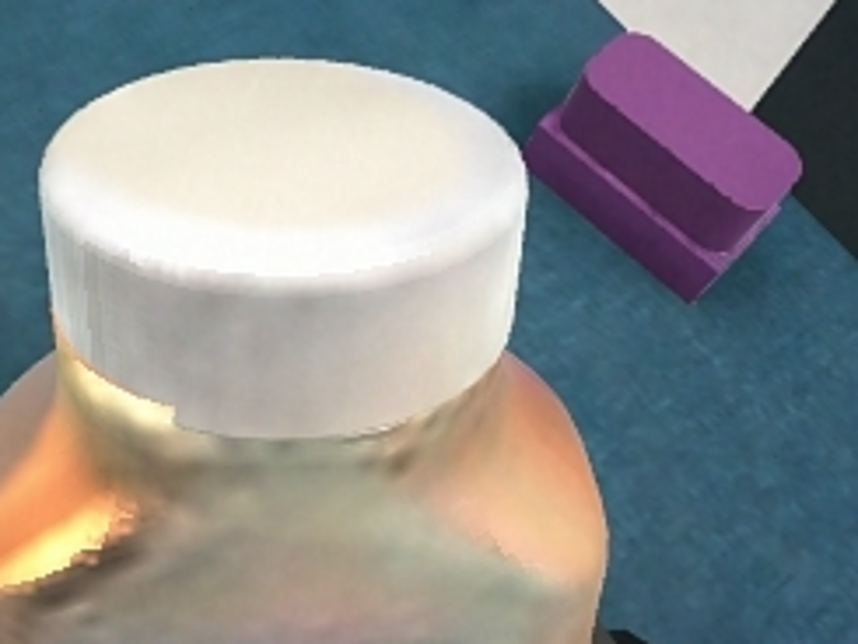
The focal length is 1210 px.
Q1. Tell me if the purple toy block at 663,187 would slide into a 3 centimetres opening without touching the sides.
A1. No

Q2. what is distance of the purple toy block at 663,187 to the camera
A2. About 12.1 inches

